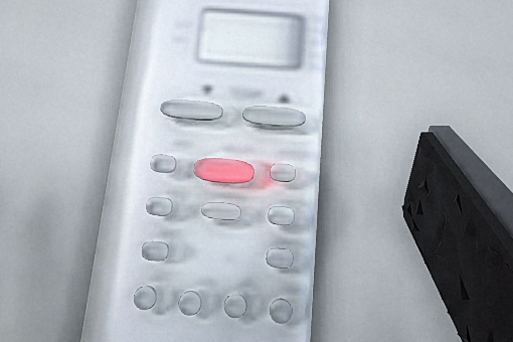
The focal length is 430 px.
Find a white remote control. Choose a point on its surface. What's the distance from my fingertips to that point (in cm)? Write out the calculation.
Where the fingertips would meet: pixel (189, 174), depth ~ 9.3 cm
White remote control: pixel (173, 309), depth ~ 9.7 cm
Ahead = object depth - fingertip depth = 9.7 - 9.3 = 0.4 cm
Right of the fingertips ~ -0.4 cm
Down from the fingertips ~ 3.0 cm
Straight-line distance = sqrt(ahead**2 + right**2 + down**2) = sqrt(0.4**2 + (-0.4)**2 + 3.0**2) = 3.1 cm
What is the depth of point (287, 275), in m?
0.099
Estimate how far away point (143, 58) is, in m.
0.111
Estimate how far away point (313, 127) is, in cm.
10.7
